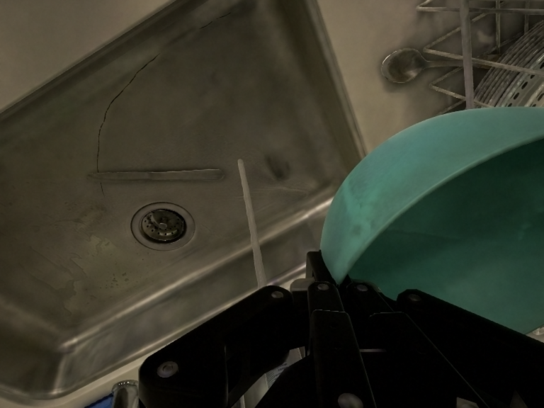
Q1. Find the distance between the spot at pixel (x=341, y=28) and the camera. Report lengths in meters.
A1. 0.327 m.

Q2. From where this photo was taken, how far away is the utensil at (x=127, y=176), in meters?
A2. 0.513 m.

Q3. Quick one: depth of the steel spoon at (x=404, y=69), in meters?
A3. 0.362 m.

